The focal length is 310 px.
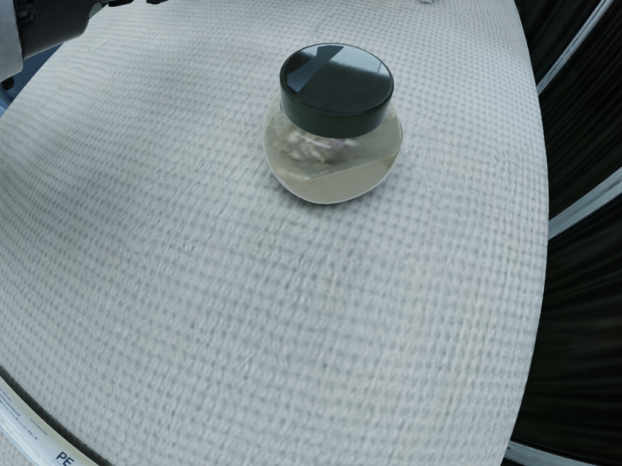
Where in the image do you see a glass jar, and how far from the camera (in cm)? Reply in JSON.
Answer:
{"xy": [316, 167], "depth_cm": 17.5}

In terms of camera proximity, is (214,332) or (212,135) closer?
(214,332)

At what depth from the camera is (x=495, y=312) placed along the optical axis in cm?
21.1

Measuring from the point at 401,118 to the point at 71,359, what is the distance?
35.8 centimetres

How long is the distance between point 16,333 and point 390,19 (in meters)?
0.56

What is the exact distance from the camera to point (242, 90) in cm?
28.0

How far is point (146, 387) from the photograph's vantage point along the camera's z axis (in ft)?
0.61

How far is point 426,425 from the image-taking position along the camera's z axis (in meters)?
0.18

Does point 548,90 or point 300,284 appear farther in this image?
point 548,90

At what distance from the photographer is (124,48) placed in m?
0.32

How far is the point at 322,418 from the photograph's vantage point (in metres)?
0.18

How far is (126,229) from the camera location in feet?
0.75

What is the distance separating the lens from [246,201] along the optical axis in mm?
238

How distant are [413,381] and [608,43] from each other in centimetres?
85.2

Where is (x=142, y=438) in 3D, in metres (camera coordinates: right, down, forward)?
(-0.123, 0.150, 0.171)

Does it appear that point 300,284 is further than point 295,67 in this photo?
Yes

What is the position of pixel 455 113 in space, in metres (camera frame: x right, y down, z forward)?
(0.146, -0.121, 0.278)

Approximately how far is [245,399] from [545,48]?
1.04 m
